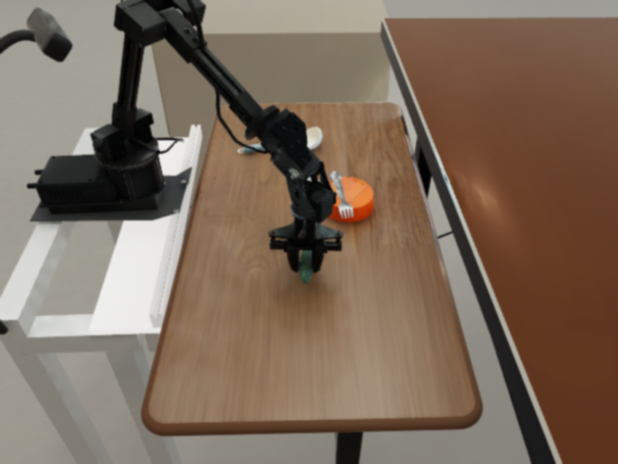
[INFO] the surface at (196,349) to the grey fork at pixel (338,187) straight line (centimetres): 35.7
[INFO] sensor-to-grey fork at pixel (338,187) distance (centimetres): 89.4
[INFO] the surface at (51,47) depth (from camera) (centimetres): 57.9
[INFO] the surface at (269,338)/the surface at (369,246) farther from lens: surface at (369,246)
